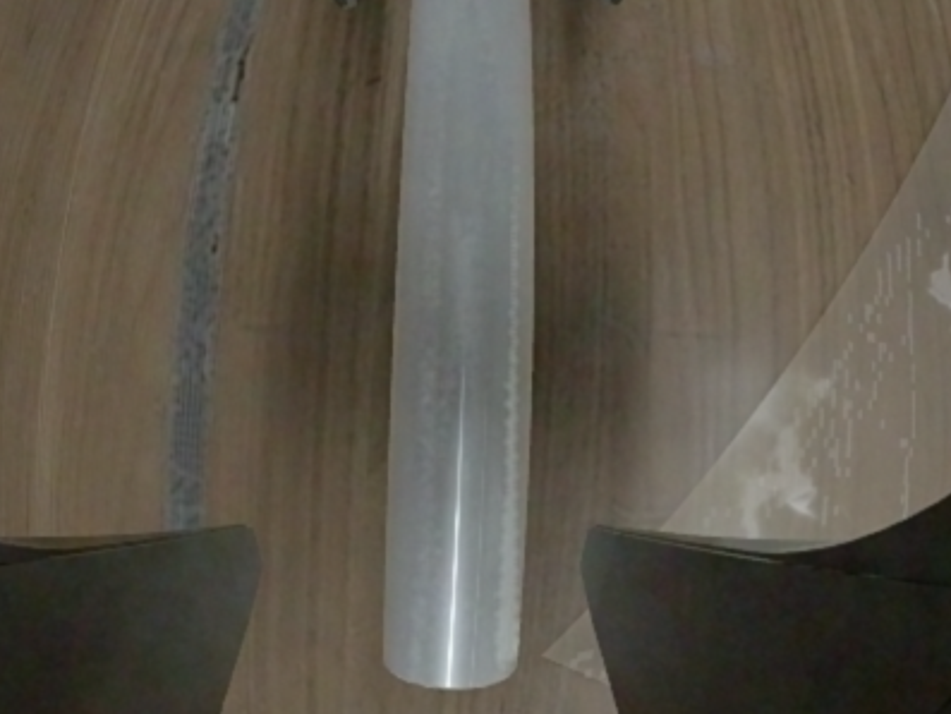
The gripper's remaining advance to be level with the surface at (x=228, y=418) is 4.2 inches.
The Euclidean distance from the gripper fingertips to the surface at (x=298, y=559) is 4.8 inches.
To line up with the surface at (x=228, y=418), the gripper must shift left.
